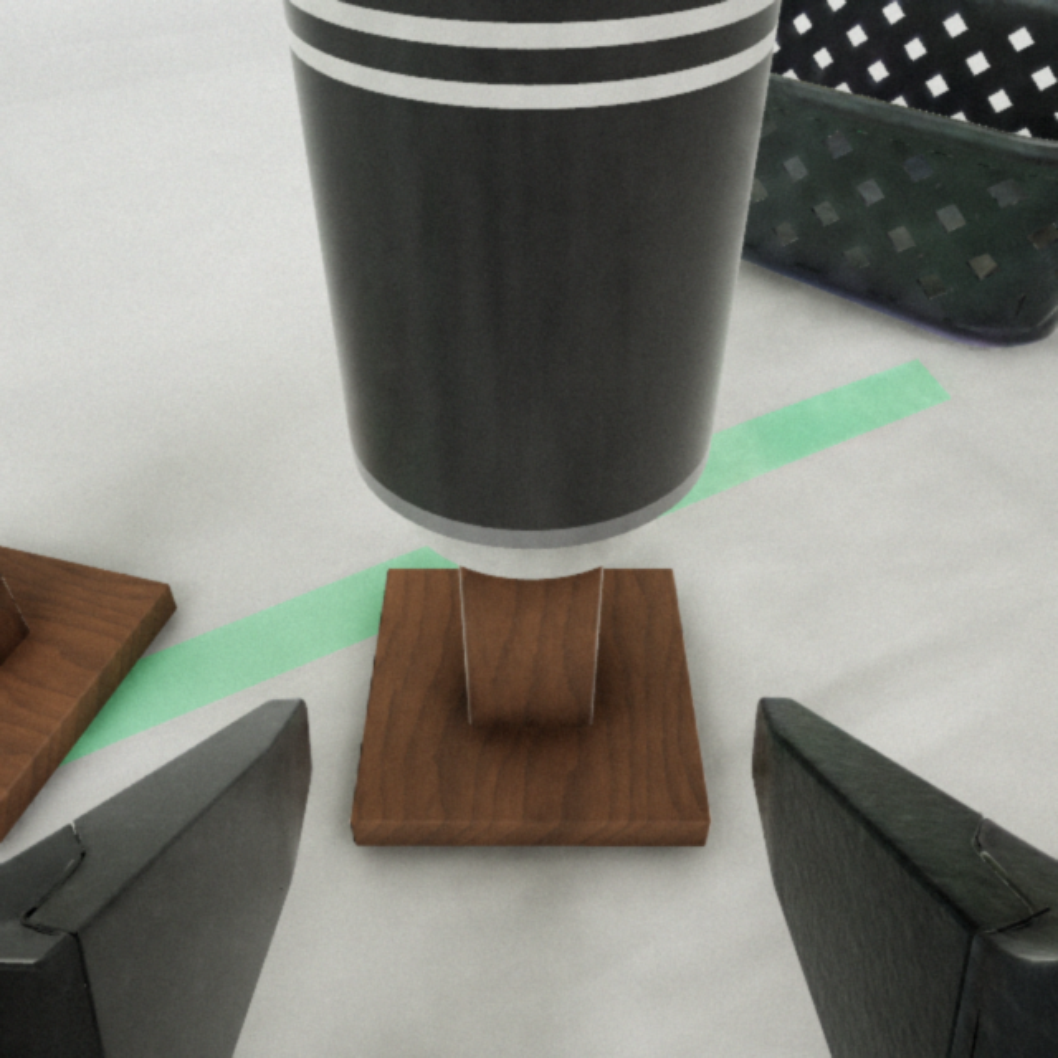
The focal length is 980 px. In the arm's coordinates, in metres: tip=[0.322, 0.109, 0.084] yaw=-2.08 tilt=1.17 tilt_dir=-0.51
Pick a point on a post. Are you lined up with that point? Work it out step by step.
Post: at (571, 668)
Where the gripper would land if lowered straight down: (531, 931)
Gap right in the image ≈ 0.007 m
Gap up in the image ≈ 0.033 m
Image right, in the arm's axes = (cos(yaw), sin(yaw)) = (cos(-2.08), sin(-2.08)) = (-0.487, -0.873)
Image up, in the arm's axes = (-sin(yaw), cos(yaw)) = (0.873, -0.487)
Move = gap right × image right + gap up × image up = 0.007 × (-0.487, -0.873) + 0.033 × (0.873, -0.487) = (0.025, -0.022) m
New position = tip + move = (0.322, 0.109) + (0.025, -0.022) = (0.347, 0.087) m
Distance to move = √(0.025² + (-0.022)²) = 0.033 m
Lined up (within 0.02 m)? 0.033 ≥ 0.02, so no
